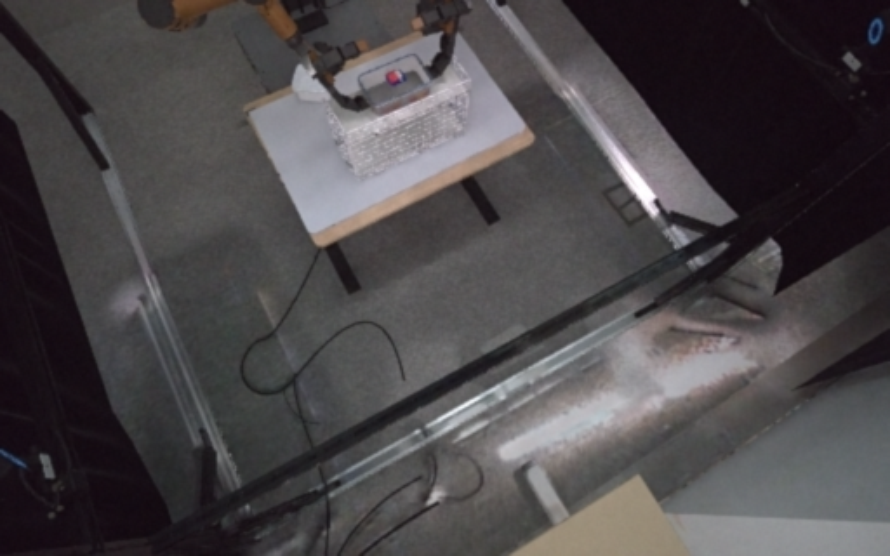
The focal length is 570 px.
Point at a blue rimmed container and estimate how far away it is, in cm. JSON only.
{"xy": [378, 87], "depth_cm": 159.3}
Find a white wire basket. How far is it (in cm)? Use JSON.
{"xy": [369, 131], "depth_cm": 162.4}
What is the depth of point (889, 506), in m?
0.988
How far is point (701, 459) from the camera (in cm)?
212.3
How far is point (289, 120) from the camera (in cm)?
187.8
